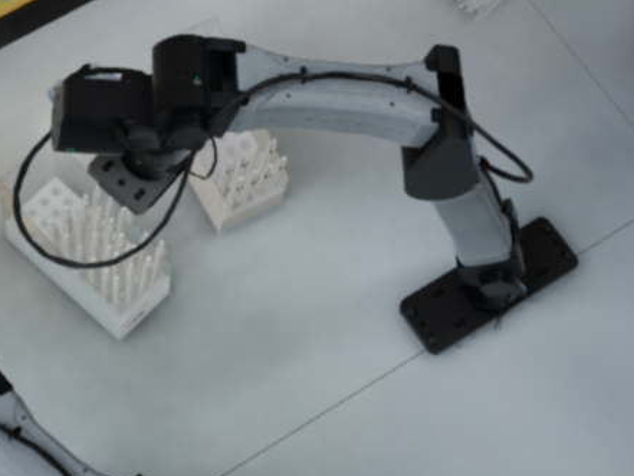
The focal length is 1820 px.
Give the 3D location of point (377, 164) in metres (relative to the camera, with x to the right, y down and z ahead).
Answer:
(0.067, -0.082, 2.033)

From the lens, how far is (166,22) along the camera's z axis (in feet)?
6.816

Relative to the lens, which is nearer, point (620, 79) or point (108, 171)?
point (108, 171)

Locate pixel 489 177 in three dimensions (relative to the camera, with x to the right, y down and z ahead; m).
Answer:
(0.162, -0.057, 1.713)

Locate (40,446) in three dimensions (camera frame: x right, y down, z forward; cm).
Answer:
(-22.9, 17.3, 151.1)

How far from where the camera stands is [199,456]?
73.93 inches

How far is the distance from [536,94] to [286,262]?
36.1 centimetres

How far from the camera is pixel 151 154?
59.62 inches

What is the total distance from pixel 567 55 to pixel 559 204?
0.192 meters

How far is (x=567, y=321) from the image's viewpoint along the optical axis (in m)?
1.982

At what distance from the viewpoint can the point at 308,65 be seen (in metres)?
1.521

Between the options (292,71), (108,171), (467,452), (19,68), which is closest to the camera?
(292,71)

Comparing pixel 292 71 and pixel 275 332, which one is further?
pixel 275 332

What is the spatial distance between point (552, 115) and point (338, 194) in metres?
0.270

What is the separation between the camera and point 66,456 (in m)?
1.498

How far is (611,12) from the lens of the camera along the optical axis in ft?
7.037

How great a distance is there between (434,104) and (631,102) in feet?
2.016

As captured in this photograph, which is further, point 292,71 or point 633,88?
point 633,88

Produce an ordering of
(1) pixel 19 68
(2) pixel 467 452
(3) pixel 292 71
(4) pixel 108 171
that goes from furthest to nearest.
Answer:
(1) pixel 19 68
(2) pixel 467 452
(4) pixel 108 171
(3) pixel 292 71

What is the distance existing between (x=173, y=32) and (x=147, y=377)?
0.416m

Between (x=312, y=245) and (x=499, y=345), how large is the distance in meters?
0.229

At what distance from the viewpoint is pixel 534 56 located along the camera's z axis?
2110mm

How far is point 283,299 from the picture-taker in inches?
77.04
